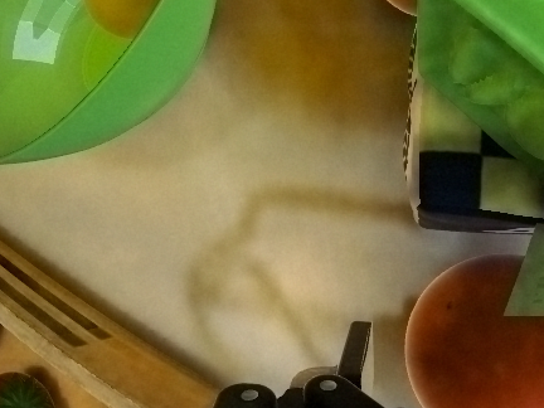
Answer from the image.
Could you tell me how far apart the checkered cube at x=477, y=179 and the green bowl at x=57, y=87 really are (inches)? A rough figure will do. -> 9 in
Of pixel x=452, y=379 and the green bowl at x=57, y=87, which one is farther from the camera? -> The green bowl at x=57, y=87
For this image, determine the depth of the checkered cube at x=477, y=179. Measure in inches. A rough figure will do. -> 5 in
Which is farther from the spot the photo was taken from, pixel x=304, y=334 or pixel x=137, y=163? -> Pixel x=137, y=163
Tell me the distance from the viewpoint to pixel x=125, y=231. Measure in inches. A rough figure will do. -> 9 in
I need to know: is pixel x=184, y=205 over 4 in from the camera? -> Yes
